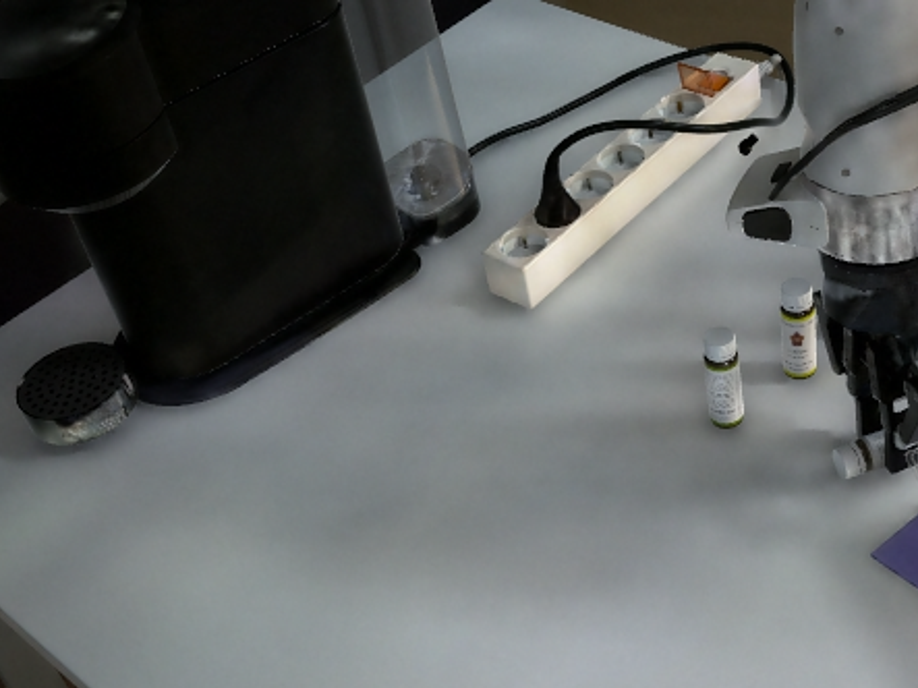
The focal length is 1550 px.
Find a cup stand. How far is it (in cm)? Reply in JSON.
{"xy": [69, 432], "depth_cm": 116.7}
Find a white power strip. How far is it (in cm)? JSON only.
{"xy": [529, 276], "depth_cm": 119.7}
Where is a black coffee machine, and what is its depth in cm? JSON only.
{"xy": [222, 193], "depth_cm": 113.3}
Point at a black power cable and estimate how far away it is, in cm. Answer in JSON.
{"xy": [732, 46], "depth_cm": 141.4}
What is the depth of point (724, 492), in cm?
104.7
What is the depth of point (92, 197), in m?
1.05
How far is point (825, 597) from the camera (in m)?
0.97
